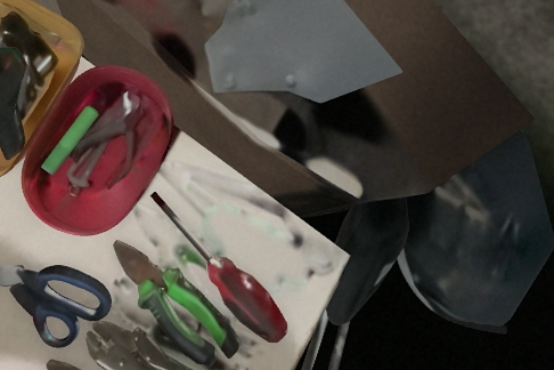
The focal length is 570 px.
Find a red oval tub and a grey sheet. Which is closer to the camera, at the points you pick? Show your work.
Red oval tub: pixel (63, 207), depth ≈ 60.7 cm
Grey sheet: pixel (317, 62), depth ≈ 69.2 cm
Compare the depths: 60.7 < 69.2
Answer: red oval tub
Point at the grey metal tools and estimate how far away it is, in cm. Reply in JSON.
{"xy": [91, 152], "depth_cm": 61.4}
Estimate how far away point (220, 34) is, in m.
0.689
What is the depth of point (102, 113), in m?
0.629
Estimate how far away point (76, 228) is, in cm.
58.8
